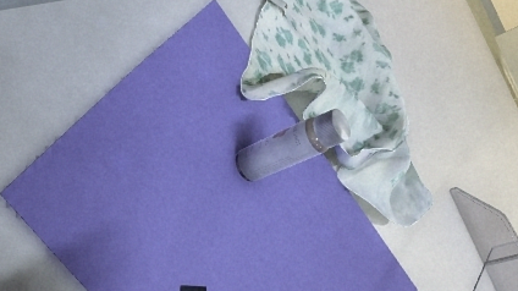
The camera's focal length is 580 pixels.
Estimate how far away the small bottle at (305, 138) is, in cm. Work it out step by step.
Actual size ≈ 7.9 cm
Edges: (238, 171), (346, 120)
Size in the image = √((346 − 238)² + (171 − 120)²) = 119 px
Distance = focal length × actual size / size in the image = 580 × 7.9 / 119 = 38.5 cm
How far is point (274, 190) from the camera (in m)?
0.421
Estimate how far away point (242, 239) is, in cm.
37.6
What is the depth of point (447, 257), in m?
0.622
